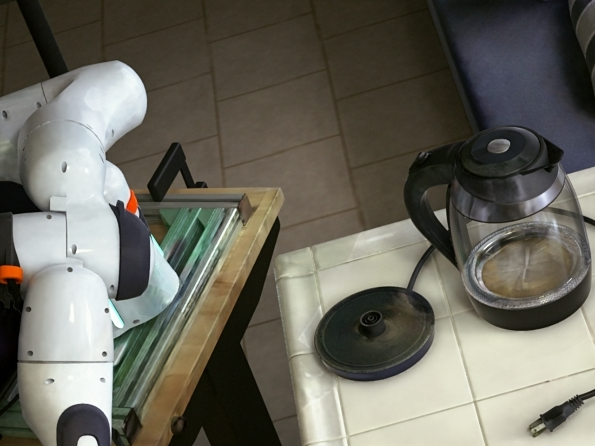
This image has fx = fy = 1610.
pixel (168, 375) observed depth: 2.34 m
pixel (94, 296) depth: 1.84 m
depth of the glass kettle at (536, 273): 1.87 m
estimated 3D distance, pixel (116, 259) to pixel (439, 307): 0.41 m
